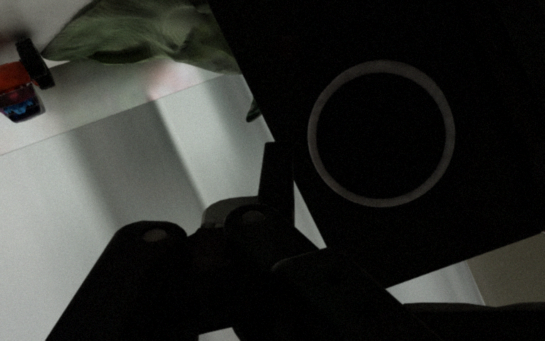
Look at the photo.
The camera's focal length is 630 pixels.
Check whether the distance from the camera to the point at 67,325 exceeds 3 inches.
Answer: yep
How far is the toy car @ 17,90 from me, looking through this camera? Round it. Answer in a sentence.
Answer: I'd estimate 16 inches.
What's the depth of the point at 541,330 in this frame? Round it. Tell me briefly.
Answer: Around 4 inches.
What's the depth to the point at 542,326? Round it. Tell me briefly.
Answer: Roughly 4 inches.
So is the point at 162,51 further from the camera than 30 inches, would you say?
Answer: nope
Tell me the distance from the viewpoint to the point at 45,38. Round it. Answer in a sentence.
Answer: It's about 18 inches away.
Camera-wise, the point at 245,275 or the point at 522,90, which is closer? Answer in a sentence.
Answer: Pretty sure it's the point at 245,275.
